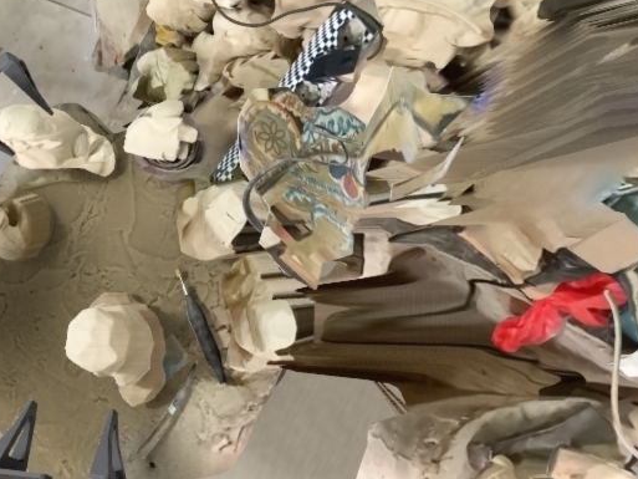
Work out how far the pale figurine at pixel 137,334 is from the camera's viewpoint. Tell me briefly. Answer: Depth: 78.6 cm.
Determine whether the spot at pixel 96,57 is located at a distance greater than 200 cm from the camera. Answer: No
What's the depth to the spot at pixel 217,102? Tell me briefly. Answer: Looks like 92.8 cm.
Give the depth of the spot at pixel 544,234 relative to the camera. Tell me briefly. Answer: Maybe 88.6 cm.
Is it the case that the spot at pixel 0,134 lies farther from the camera than the spot at pixel 466,403? Answer: No
the depth at the spot at pixel 469,288? Answer in a sentence. Answer: It's roughly 109.8 cm from the lens.
